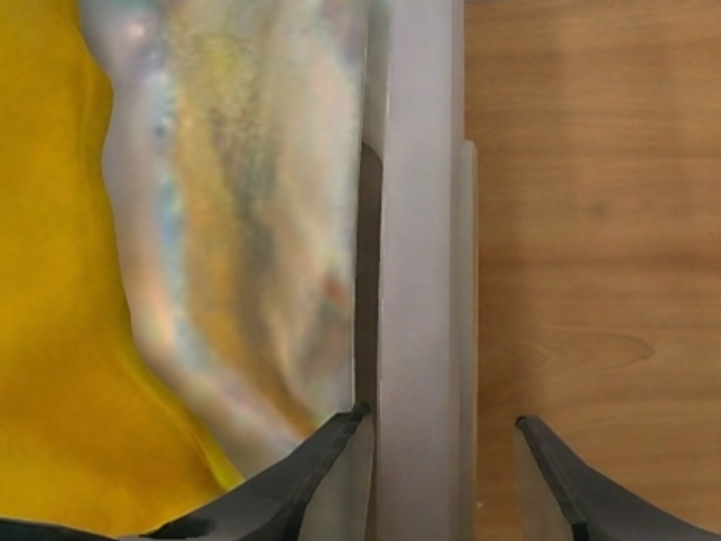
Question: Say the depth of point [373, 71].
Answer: 197 mm

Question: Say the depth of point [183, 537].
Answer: 74 mm

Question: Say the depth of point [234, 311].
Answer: 138 mm

